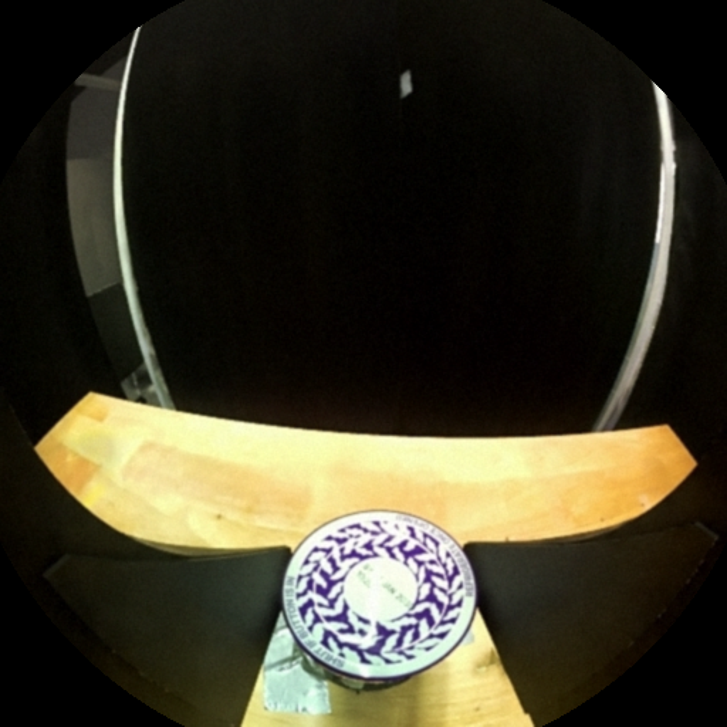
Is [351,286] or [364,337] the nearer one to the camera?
[351,286]

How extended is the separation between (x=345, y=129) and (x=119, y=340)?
162.2 centimetres

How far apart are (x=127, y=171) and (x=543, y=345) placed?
0.964m

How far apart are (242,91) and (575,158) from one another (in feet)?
2.108

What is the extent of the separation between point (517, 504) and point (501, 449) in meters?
0.086

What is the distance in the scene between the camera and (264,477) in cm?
28.3

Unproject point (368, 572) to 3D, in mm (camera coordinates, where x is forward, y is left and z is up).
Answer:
(74, -2, -69)

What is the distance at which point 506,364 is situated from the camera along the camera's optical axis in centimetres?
56.5

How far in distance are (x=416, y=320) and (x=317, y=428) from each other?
1.185 feet

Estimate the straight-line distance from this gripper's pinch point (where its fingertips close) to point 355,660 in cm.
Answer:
4.2

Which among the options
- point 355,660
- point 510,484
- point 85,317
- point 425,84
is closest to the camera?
point 355,660

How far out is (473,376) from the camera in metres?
0.599

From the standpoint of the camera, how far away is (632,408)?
435 millimetres

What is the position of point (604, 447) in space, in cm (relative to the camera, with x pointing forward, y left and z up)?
(29.5, -36.1, -12.7)

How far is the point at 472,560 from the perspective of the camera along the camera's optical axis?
0.246ft

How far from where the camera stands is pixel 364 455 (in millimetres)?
320

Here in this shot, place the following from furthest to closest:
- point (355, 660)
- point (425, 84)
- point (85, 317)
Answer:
1. point (85, 317)
2. point (425, 84)
3. point (355, 660)

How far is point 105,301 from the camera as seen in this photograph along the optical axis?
1.028 meters

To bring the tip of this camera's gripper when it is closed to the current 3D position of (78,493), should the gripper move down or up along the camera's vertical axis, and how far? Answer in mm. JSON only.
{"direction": "down", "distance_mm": 101}

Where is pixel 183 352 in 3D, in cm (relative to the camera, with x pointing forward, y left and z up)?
(62.9, 47.2, 2.8)

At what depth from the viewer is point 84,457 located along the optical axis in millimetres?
253

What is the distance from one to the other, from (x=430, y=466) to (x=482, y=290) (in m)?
0.365

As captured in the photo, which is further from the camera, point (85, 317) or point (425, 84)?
point (85, 317)

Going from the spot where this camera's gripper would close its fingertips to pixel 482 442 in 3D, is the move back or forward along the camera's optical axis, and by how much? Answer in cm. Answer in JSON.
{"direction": "forward", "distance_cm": 24.6}

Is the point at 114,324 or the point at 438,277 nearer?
the point at 438,277

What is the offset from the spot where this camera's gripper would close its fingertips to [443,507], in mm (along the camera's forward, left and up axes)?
(167, -78, -76)

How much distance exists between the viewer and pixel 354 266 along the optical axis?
18.15 inches
